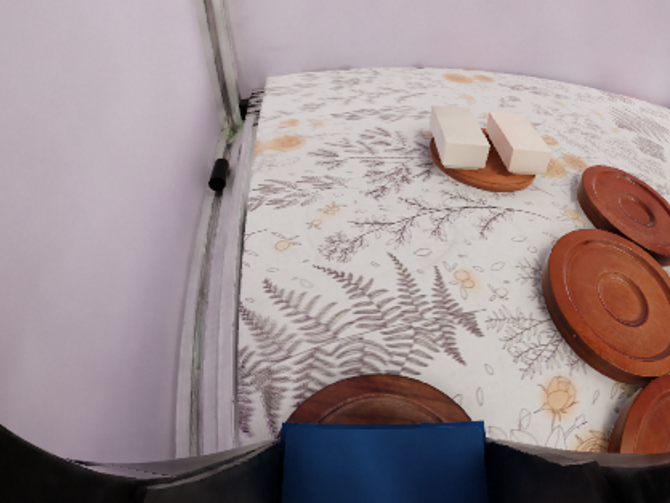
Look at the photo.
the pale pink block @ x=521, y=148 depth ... 9.0 inches
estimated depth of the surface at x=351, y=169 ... 10.5 inches
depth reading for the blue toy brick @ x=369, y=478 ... 3.3 inches
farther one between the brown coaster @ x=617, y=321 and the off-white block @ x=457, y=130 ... the off-white block
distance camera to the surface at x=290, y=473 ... 3.4 inches
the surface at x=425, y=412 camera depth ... 5.4 inches
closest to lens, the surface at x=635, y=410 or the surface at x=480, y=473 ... the surface at x=480, y=473
